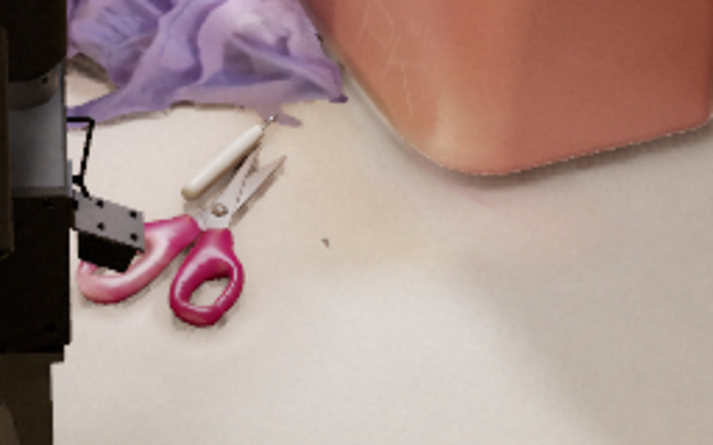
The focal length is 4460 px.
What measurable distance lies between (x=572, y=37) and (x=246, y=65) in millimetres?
204

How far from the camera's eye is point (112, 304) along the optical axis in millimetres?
2219

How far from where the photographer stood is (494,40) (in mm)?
2255

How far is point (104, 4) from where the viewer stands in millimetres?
2404

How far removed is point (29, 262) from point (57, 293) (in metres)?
0.021

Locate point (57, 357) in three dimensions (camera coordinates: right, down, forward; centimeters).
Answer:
(-13.0, 5.8, 193.1)

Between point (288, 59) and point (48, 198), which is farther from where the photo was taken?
point (288, 59)

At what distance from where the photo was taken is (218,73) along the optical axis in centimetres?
237.5

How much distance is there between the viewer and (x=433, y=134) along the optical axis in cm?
230.1

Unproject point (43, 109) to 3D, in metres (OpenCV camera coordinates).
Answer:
(-0.135, -0.048, 1.916)

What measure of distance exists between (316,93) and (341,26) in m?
0.038

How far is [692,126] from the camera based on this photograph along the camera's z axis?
7.678 ft

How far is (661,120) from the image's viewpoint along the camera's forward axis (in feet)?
7.639

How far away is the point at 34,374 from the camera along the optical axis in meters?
1.962

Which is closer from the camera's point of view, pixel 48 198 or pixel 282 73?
pixel 48 198

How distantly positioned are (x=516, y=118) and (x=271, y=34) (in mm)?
180

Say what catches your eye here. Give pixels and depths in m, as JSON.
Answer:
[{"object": "pink scissors", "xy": [174, 240], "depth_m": 2.253}, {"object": "white handled seam ripper", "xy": [240, 148], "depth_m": 2.315}]

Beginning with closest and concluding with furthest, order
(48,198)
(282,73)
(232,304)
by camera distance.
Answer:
(48,198) < (232,304) < (282,73)
